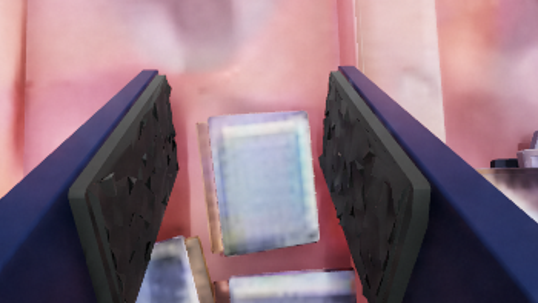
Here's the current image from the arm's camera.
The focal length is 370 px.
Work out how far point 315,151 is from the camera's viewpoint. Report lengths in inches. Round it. The camera is 4 in from point 315,151.
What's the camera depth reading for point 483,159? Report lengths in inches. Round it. Close to 4 in.
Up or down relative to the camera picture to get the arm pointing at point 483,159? It's down.
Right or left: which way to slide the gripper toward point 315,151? I'm going with right.
